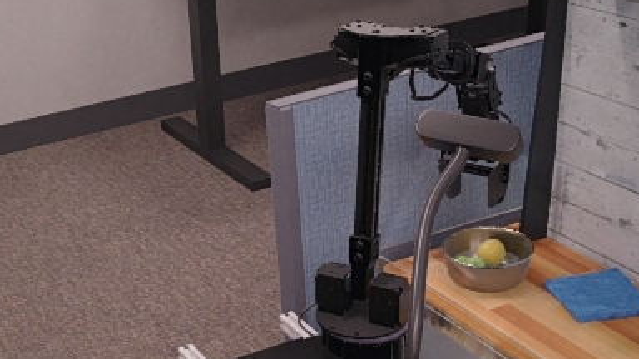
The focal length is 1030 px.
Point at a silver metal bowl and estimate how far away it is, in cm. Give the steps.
Pixel: (461, 271)
Opposite edges: (445, 259), (530, 259)
Span in the image = 530 − 445 = 85 px
True span ≈ 10.5 cm
Distance from the camera = focal length × true span / span in the image = 1030 × 10.5 / 85 = 127.2 cm
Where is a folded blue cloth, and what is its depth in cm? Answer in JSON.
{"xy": [591, 301], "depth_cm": 128.2}
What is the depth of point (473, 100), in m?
1.249
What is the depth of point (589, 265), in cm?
137.8
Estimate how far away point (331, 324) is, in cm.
109.4
